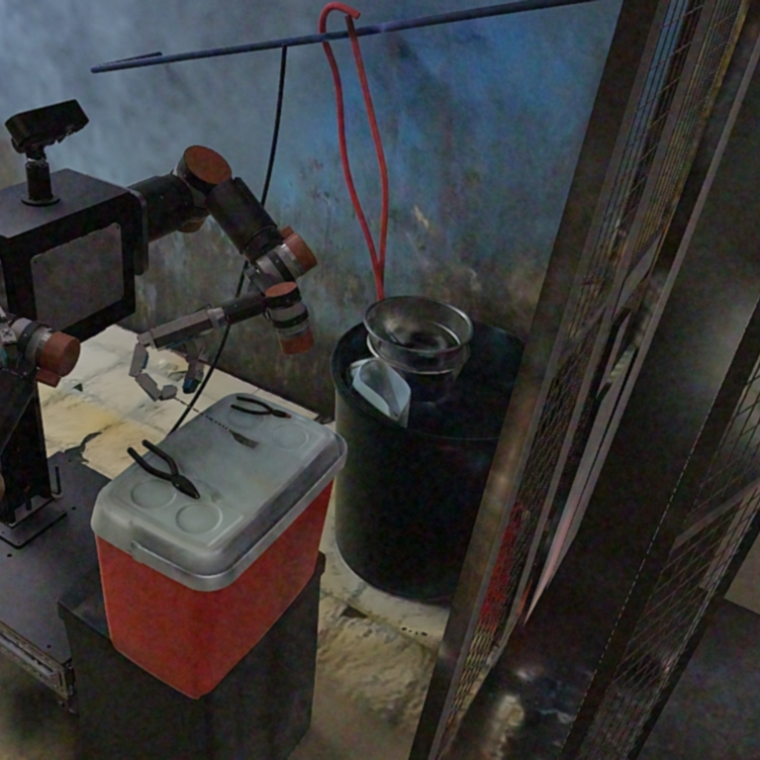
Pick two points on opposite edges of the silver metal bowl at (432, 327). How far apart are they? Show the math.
Real size ≈ 30.1 cm
Edge pixels: (363, 322), (467, 342)
Apparent size = sqrt((467 - 363)^2 + (342 - 322)^2) = 106 px
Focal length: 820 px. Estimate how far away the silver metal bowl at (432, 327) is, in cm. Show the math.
Depth = focal length * real size / apparent size = 820 * 30.1 / 106 = 232.8 cm
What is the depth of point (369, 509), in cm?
239.4
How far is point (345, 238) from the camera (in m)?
2.86
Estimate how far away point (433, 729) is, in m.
1.68
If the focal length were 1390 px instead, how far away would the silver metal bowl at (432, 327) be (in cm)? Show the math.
Depth = focal length * real size / apparent size = 1390 * 30.1 / 106 = 394.7 cm
